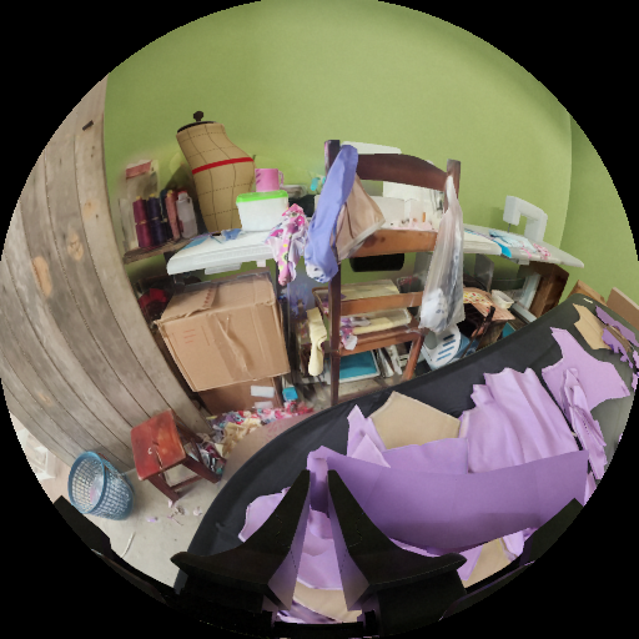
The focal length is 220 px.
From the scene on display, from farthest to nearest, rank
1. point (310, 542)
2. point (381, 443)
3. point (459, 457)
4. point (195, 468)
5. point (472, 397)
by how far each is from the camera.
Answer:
point (195, 468), point (472, 397), point (381, 443), point (459, 457), point (310, 542)

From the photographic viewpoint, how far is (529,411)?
13.9 centimetres

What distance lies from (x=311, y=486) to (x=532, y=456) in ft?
0.644

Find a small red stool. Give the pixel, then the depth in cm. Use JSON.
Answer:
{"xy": [155, 443], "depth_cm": 51.9}

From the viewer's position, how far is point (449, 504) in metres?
0.060

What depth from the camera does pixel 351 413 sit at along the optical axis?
0.617 ft

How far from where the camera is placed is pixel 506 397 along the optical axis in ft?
0.538

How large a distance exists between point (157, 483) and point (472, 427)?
87.9cm

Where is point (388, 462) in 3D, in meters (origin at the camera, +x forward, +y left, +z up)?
(0.138, -0.052, -0.107)

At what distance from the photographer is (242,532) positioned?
3.75 inches

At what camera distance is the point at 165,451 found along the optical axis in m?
0.507

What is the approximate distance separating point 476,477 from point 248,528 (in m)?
0.142

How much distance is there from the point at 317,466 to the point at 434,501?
6.0cm

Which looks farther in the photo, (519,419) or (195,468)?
(195,468)

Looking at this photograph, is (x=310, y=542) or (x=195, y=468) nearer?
(x=310, y=542)

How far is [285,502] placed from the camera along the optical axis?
0.069 meters

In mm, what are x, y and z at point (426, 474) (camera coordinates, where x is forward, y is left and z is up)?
(82, -52, -76)

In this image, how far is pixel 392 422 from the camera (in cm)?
16.8
